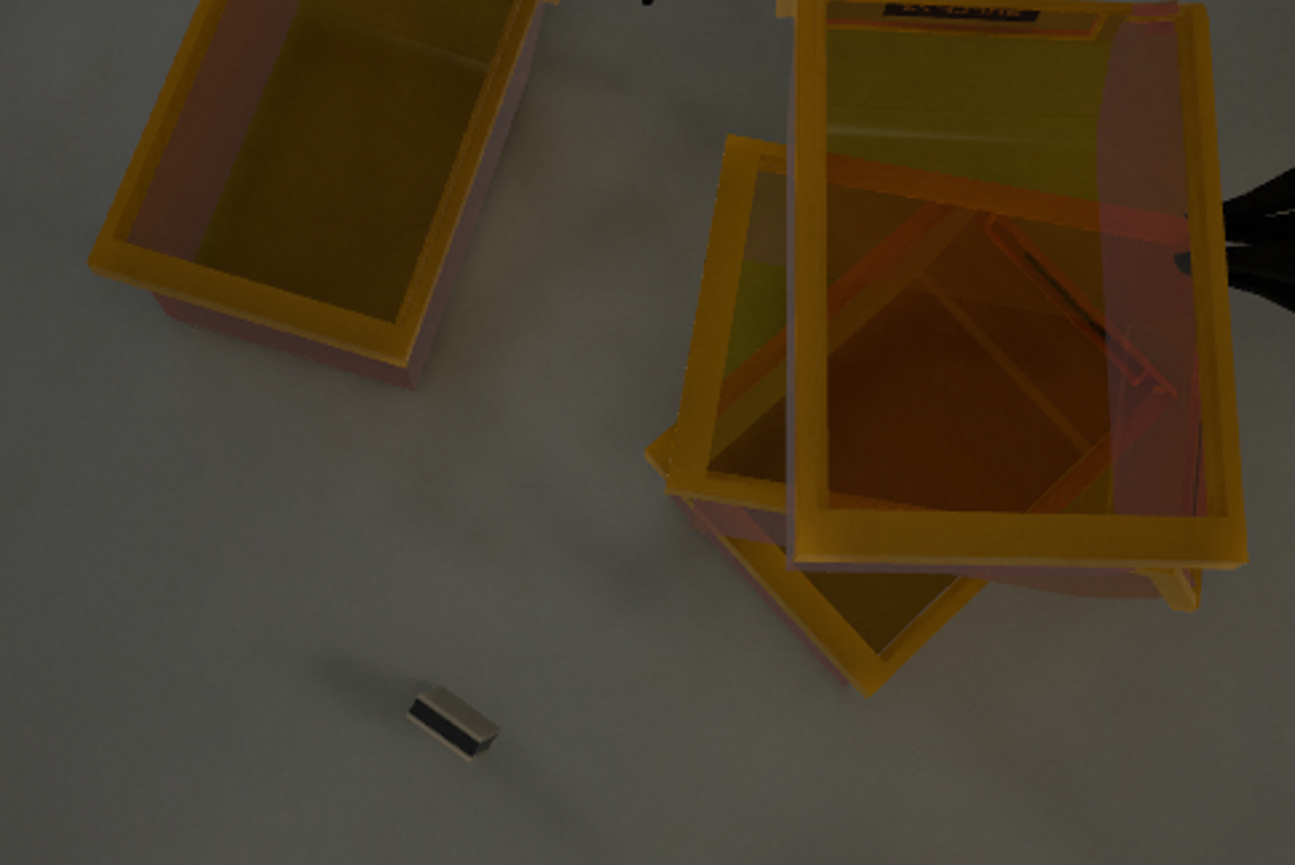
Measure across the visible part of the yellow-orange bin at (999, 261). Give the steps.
Real size ≈ 15.2 cm
Edges: (787, 282), (1227, 273)
Size in pixels = sqrt((1227 - 787)^2 + (282 - 273)^2) = 440 px
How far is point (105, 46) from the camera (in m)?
1.062
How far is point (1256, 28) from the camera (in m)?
1.147
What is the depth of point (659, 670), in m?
0.993
